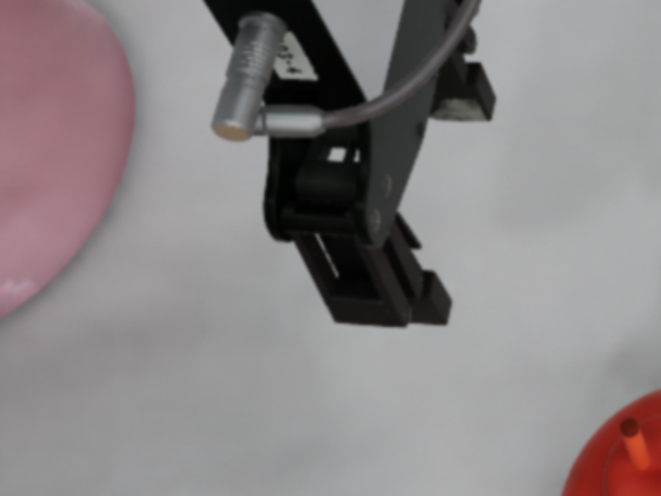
Q1. How far back from the lens is the spot at pixel column 386, row 45? Spell it out.
A1. five hundred sixty-six millimetres

Q2. Find the depth of the spot at pixel column 531, row 221. Spell it out.
A2. seven hundred seventy-five millimetres

Q3. How far is the spot at pixel column 89, row 394 from me, looking through this camera? Spell it out.
A3. eight hundred thirteen millimetres

